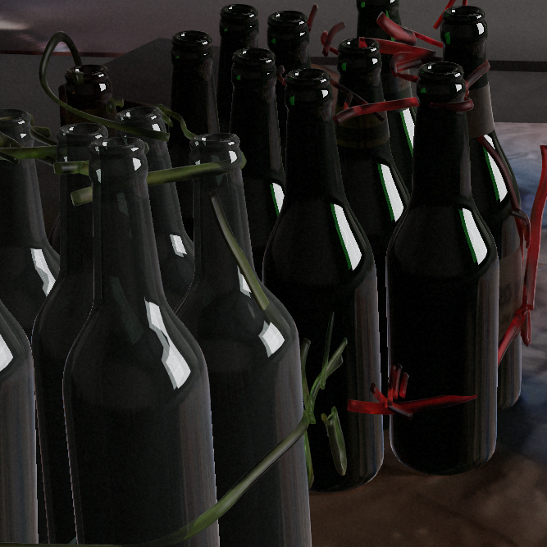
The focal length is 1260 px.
Give the 3D distance separating the spot at pixel (x=451, y=398) and the spot at pixel (x=307, y=462). Report lengths in cm. Digits only. Answer: 12.2
distance camera the spot at pixel (x=539, y=210)
Report lengths in cm. Digits only. Answer: 83.1
Judging from the image, how far is the spot at pixel (x=151, y=98) from the spot at pixel (x=157, y=45)? Report lengths in cm. Digits only. Answer: 17.0
Which has more distance from the camera: the spot at pixel (x=151, y=98) or the spot at pixel (x=451, y=398)? Answer: spot at pixel (x=151, y=98)
